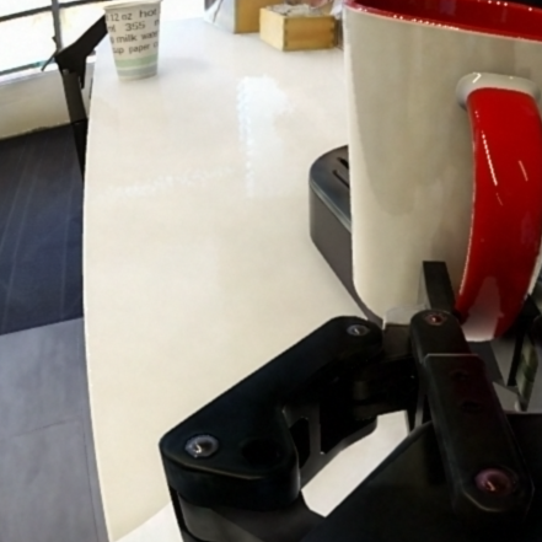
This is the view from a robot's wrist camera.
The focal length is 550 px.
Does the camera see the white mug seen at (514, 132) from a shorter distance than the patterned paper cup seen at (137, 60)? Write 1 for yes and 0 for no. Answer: 1
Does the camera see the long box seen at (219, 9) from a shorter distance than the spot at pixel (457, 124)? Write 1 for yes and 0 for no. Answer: 0
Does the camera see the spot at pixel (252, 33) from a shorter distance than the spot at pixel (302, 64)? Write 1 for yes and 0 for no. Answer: 0
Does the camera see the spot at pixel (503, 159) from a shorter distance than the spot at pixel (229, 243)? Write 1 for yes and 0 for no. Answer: 1
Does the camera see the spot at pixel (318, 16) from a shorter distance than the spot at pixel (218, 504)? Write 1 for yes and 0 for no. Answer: 0
